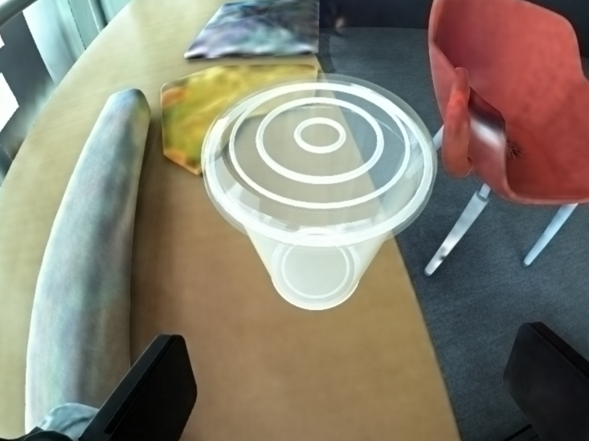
Straight-line range from the fingertips to the long tube at (85,358): 6.3in.
Distance from the claw tips to the spot at pixel (11,308) is estimated at 12.3in.
Straight-line range from the fingertips to the spot at pixel (76,312): 6.7in.
The horizontal offset in the image from the tool tip to the spot at pixel (291,41) is 1.8in left.
